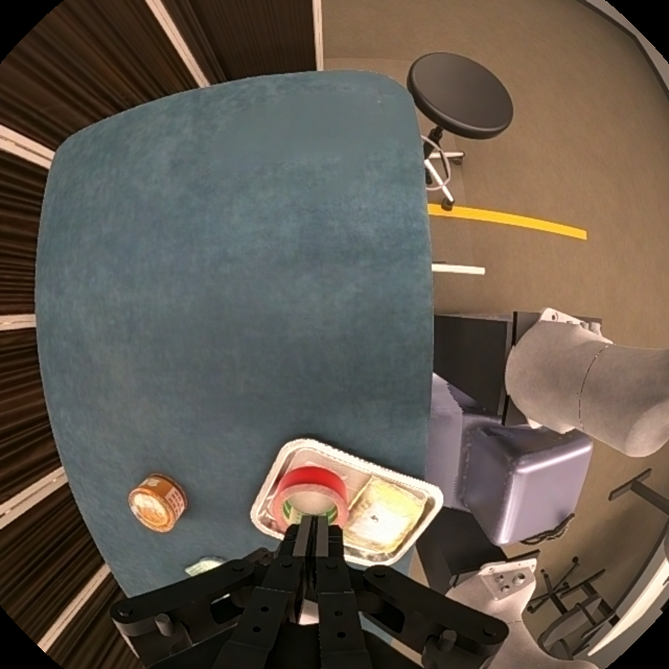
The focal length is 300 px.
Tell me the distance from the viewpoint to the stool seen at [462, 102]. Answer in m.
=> 0.522
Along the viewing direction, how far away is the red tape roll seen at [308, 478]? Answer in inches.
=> 13.9
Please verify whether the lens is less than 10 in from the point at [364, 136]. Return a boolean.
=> False
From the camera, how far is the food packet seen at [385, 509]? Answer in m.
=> 0.358
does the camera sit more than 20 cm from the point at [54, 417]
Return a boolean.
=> True
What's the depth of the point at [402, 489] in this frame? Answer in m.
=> 0.377
